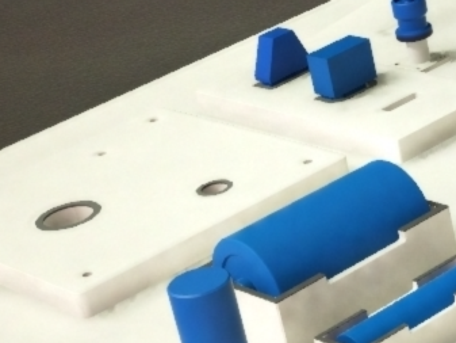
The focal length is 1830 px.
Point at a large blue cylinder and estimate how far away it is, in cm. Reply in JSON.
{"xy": [311, 241], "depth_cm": 51.0}
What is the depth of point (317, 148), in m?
0.622
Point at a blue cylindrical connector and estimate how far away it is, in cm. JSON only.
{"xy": [407, 22], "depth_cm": 69.0}
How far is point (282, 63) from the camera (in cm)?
68.5
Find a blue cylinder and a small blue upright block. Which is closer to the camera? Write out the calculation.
Blue cylinder: at (207, 307), depth ≈ 44.1 cm
Small blue upright block: at (276, 54), depth ≈ 68.2 cm
Compare the depths: 44.1 < 68.2
Closer to the camera: blue cylinder
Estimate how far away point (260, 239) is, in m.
0.506
